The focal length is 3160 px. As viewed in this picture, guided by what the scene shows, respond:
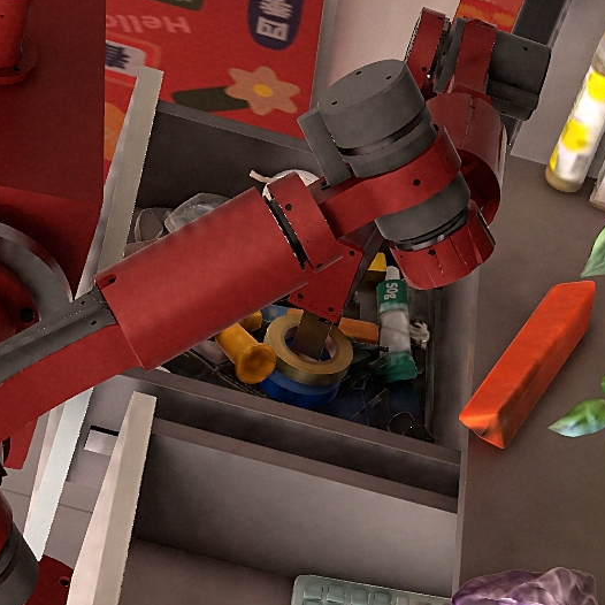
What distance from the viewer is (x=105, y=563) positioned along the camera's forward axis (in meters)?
2.216

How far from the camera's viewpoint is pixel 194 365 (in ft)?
8.237

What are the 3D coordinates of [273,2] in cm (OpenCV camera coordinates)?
(-4.2, -42.5, 448.6)

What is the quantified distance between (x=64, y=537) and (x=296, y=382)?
110.7cm

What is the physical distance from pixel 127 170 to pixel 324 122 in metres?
0.510

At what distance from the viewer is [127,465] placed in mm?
2297

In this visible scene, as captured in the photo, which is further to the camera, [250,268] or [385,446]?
[385,446]

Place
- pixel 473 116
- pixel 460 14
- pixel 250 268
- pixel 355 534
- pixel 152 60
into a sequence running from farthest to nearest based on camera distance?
pixel 152 60 > pixel 460 14 > pixel 355 534 > pixel 473 116 > pixel 250 268

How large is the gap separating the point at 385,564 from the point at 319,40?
2125mm

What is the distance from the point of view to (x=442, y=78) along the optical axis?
2.367 meters

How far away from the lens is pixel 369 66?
209.2 cm

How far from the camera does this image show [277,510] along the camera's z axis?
237.5cm

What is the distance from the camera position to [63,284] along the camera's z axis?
225.9 cm

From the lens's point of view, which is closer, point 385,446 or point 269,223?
point 269,223

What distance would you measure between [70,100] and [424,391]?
45.5 centimetres

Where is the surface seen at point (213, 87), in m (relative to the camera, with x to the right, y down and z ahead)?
(-0.121, -0.291, 4.295)

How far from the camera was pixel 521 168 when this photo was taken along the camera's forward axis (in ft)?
8.761
